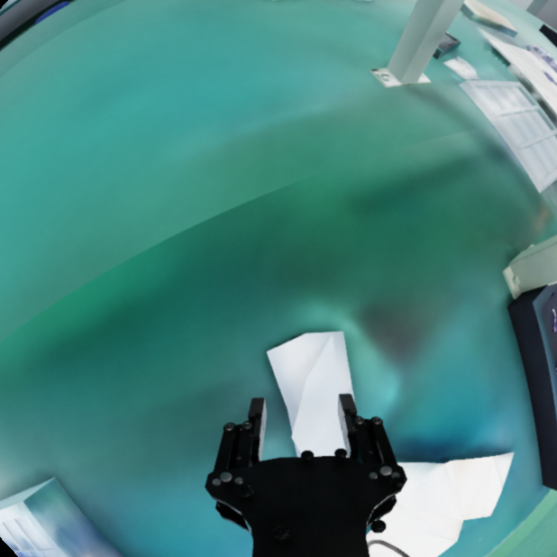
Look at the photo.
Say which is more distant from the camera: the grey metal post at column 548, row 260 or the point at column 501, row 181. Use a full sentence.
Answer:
Between the grey metal post at column 548, row 260 and the point at column 501, row 181, the object deeper in the scene is the point at column 501, row 181.
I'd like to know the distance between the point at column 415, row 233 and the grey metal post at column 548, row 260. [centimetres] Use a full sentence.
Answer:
The 3D distance between the point at column 415, row 233 and the grey metal post at column 548, row 260 comes to 14.9 centimeters.
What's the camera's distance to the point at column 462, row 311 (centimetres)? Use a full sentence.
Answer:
From where the picture was taken, the point at column 462, row 311 is about 22.1 centimeters away.
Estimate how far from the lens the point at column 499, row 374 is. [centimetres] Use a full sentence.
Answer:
The distance from the camera to the point at column 499, row 374 comes out to 20.9 centimeters.
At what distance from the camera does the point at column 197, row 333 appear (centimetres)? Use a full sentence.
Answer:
Judging by eye, the point at column 197, row 333 is 21.0 centimeters from the camera.
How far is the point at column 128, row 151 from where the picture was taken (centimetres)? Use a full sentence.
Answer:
Judging by eye, the point at column 128, row 151 is 24.2 centimeters from the camera.
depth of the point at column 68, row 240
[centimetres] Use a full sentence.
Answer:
Measured from the camera, the point at column 68, row 240 is 22.1 centimeters away.
